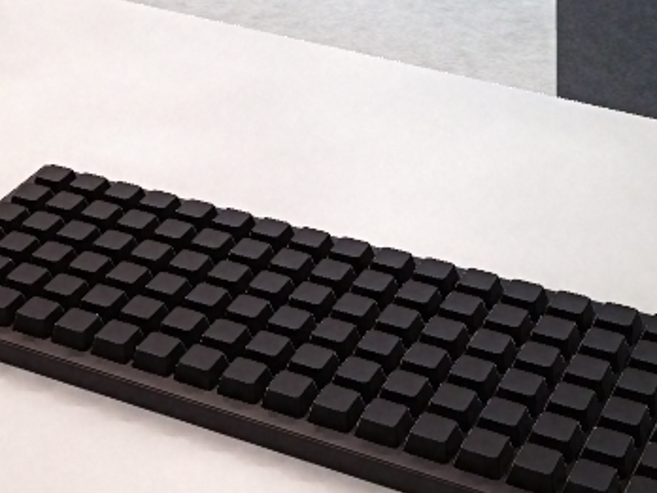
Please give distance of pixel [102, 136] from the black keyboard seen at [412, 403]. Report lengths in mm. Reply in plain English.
About 281 millimetres apart.
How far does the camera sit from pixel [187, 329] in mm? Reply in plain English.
Roughly 583 millimetres from the viewpoint.
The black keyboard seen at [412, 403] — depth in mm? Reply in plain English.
Depth: 548 millimetres.
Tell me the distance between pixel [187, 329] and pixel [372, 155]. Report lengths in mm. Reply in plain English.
Somewhere around 191 millimetres.
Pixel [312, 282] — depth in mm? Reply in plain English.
Somewhere near 616 millimetres.
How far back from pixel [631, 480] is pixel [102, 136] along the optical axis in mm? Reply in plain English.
249 millimetres, approximately.
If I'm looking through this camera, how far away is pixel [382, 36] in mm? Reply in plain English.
I'd estimate 2565 millimetres.
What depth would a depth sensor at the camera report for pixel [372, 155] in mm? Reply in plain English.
I'd say 740 millimetres.
